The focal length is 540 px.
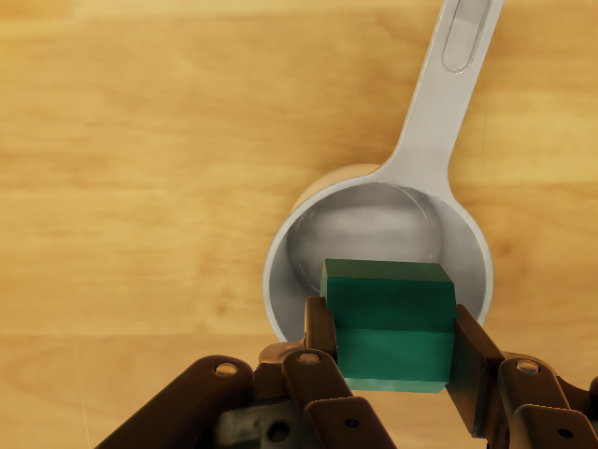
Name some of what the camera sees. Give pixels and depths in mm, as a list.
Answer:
- green toy [408, 328]: 152 mm

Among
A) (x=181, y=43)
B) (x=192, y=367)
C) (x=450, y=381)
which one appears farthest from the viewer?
(x=181, y=43)

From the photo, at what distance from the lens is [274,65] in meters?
0.239

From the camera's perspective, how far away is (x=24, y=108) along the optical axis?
0.809 ft

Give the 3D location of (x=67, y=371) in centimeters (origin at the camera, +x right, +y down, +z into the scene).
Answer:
(-12.2, 7.8, 28.5)

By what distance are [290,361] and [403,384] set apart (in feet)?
0.180

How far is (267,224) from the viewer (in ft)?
0.852

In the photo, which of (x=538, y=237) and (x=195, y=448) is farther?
(x=538, y=237)

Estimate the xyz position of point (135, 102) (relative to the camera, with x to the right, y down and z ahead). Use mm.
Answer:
(-74, -55, 245)

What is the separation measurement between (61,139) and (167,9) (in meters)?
0.077

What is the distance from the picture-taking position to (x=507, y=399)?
113 mm

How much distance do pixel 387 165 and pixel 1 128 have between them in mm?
180

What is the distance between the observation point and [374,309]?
0.507 feet

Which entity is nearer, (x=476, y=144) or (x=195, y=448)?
(x=195, y=448)

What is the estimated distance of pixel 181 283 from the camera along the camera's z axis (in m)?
0.269

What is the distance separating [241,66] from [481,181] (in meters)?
0.121

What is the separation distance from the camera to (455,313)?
15.5cm

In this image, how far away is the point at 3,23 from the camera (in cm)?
23.6
